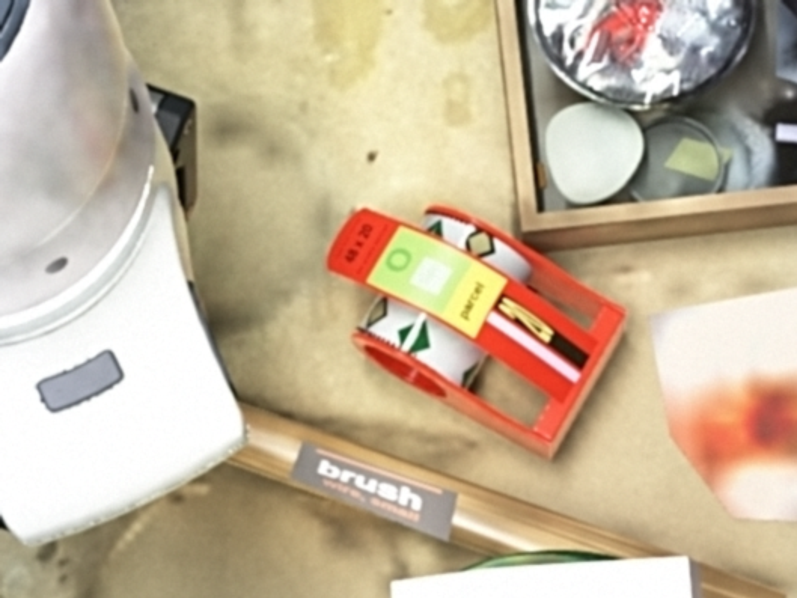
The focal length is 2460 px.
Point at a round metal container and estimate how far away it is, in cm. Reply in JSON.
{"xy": [585, 89], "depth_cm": 86.5}
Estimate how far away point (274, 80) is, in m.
0.906
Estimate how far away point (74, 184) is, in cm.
53.6
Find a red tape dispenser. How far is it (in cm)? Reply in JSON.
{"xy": [412, 326], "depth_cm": 83.9}
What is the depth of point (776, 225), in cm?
88.7
